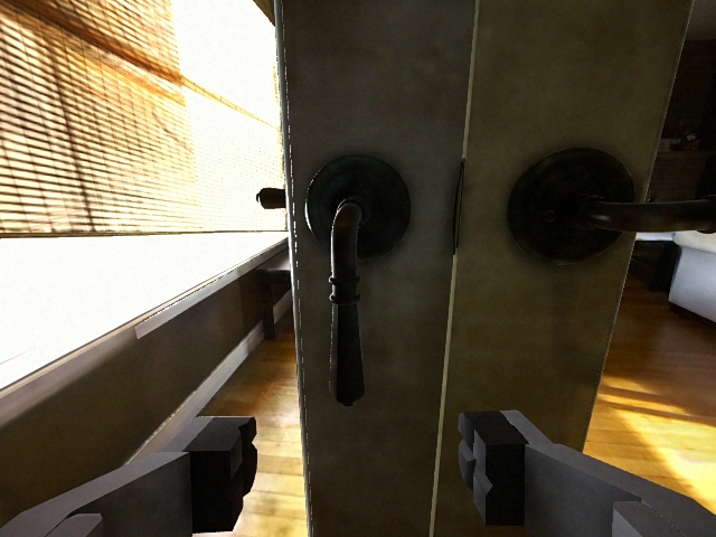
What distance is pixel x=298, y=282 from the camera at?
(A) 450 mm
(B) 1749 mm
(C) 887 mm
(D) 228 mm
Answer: D
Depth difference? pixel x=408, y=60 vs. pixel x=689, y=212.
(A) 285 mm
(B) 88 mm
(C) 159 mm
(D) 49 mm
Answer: D
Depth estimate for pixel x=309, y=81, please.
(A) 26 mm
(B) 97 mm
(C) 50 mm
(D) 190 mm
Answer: D
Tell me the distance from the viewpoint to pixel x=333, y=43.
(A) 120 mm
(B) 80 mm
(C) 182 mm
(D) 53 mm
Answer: C
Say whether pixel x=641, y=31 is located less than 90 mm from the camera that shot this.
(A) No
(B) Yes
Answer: A
